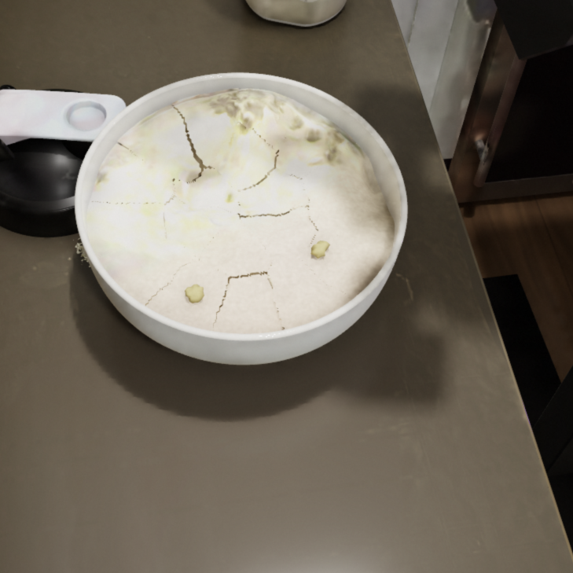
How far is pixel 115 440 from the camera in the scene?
48.0 cm

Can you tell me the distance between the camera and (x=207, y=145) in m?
0.517

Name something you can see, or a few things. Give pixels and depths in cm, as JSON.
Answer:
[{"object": "powder", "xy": [123, 221], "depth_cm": 48.4}, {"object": "white bowl", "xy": [218, 345], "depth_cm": 44.2}]

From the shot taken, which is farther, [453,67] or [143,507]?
[453,67]

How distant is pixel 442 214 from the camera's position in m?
0.566

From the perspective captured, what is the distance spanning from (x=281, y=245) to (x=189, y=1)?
0.248 meters

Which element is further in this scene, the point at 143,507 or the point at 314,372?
the point at 314,372

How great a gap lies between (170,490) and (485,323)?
19.1 centimetres

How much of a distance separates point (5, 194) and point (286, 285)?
172 mm

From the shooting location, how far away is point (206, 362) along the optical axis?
50.6 cm

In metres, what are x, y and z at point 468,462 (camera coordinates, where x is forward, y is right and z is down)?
(0.484, 0.090, 0.087)

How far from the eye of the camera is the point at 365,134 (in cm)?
51.1

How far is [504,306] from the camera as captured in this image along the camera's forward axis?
150.3cm

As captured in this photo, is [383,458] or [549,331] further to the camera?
[549,331]

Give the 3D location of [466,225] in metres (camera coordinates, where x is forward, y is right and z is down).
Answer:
(1.730, 0.320, -0.108)

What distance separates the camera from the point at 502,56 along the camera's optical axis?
4.693ft

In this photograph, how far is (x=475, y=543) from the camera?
1.514 feet

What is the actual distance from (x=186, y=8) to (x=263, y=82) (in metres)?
0.154
